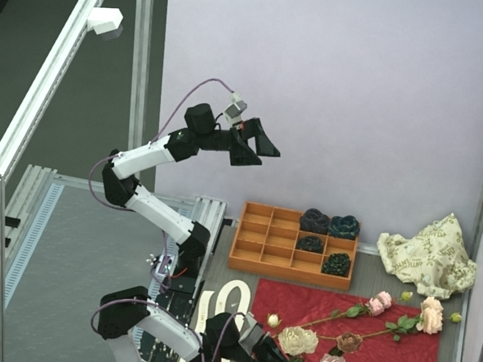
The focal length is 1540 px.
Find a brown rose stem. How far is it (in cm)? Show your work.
Position in the image: (344, 344)
Edges: (336, 340), (354, 350)
Span in the image = sqrt((354 - 336)^2 + (350 - 340)^2) = 21 px
Physical span: about 4.7 cm
Distance from the camera = focal length * physical span / span in the image = 1540 * 4.7 / 21 = 344.7 cm
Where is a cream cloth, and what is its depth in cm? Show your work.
Position in the image: (417, 261)
Edges: (394, 274), (464, 246)
Span in the image = sqrt((464 - 394)^2 + (274 - 246)^2) = 75 px
Physical span: about 21.2 cm
Distance from the camera = focal length * physical span / span in the image = 1540 * 21.2 / 75 = 435.3 cm
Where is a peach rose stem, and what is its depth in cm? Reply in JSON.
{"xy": [430, 322], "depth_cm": 419.5}
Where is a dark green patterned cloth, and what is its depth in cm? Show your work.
Position in the image: (339, 266)
Edges: (325, 261), (348, 266)
Span in the image = sqrt((348 - 325)^2 + (266 - 261)^2) = 24 px
Physical span: about 6.6 cm
Distance from the camera = focal length * physical span / span in the image = 1540 * 6.6 / 24 = 423.5 cm
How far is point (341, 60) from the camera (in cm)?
420.8
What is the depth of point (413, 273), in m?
4.366
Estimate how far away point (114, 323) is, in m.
3.593
